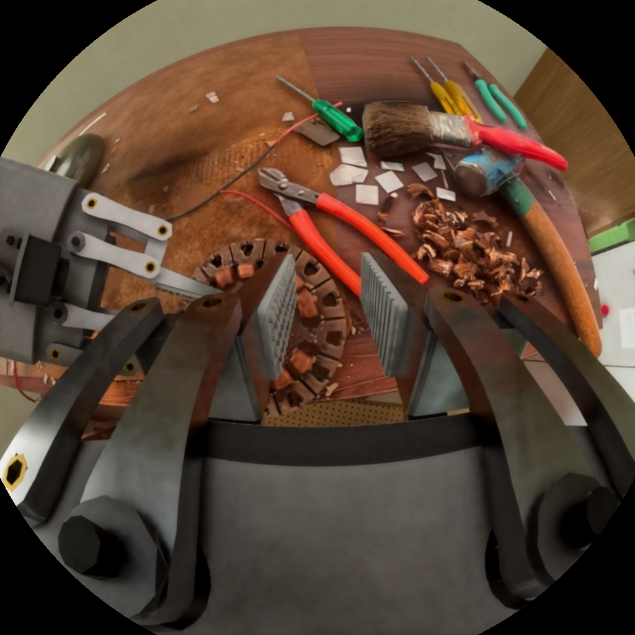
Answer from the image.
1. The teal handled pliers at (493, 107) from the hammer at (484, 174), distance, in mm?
Approx. 200 millimetres
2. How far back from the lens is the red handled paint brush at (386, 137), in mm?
Approx. 173 millimetres
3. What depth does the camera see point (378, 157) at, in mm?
Approx. 186 millimetres
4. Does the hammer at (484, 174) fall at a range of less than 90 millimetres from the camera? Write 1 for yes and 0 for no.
0
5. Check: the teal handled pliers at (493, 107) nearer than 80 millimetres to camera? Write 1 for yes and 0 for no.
0
